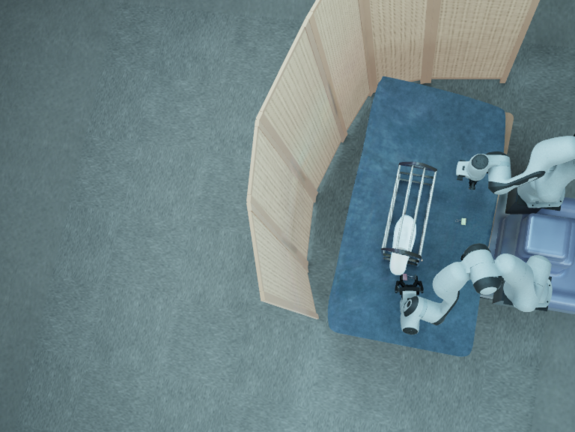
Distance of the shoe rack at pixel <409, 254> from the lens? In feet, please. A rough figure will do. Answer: 10 feet.
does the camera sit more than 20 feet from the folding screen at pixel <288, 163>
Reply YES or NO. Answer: NO.
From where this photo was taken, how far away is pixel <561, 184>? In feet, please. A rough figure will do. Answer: 9 feet.
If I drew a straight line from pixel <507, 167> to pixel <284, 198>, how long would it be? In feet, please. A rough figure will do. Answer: 3 feet.
